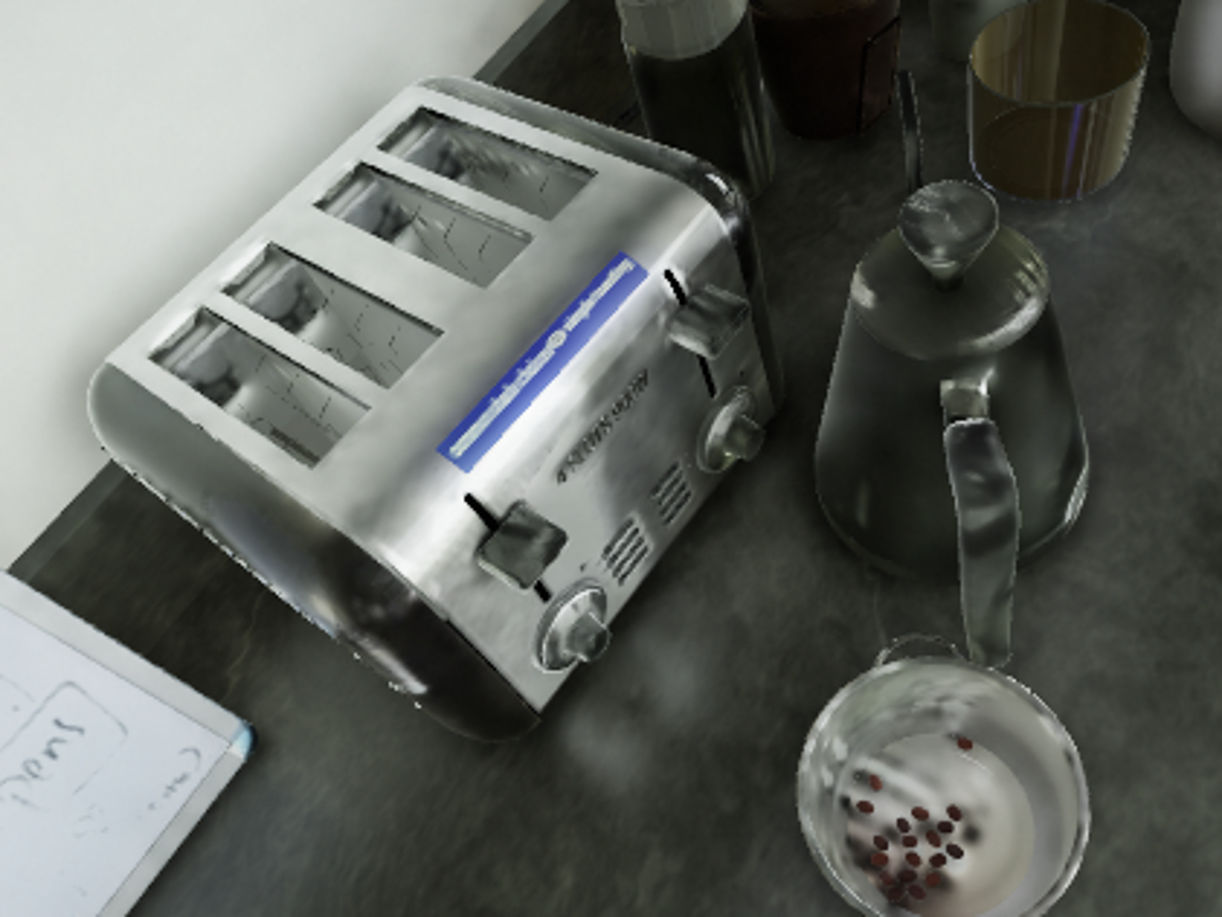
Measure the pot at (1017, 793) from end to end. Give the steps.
True size ≈ 12.0 cm
Edge pixels: (850, 904), (1047, 708)
Size in the image = √((1047 − 850)² + (904 − 708)²) = 278 px
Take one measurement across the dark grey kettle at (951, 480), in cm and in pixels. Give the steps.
True size ≈ 14.2 cm
Edge pixels: (818, 492), (1090, 468)
Size in the image = √((1090 − 818)² + (492 − 468)²) = 273 px
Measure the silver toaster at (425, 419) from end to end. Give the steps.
True size ≈ 27.5 cm
Edge pixels: (279, 597), (653, 142)
Size in the image = √((653 − 279)² + (597 − 142)²) = 589 px
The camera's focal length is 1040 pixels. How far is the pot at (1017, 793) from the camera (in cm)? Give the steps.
Depth = focal length × true size ÷ size in the image = 1040 × 12.0 ÷ 278 = 44.9 cm
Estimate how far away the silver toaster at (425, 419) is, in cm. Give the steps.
Depth = focal length × true size ÷ size in the image = 1040 × 27.5 ÷ 589 = 48.6 cm
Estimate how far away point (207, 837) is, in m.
0.564
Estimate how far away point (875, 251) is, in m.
0.484
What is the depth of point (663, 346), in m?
0.495
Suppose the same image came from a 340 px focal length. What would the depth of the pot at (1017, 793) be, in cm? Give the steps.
Depth = focal length × true size ÷ size in the image = 340 × 12.0 ÷ 278 = 14.7 cm
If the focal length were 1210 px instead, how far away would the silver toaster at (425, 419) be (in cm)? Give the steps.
Depth = focal length × true size ÷ size in the image = 1210 × 27.5 ÷ 589 = 56.5 cm
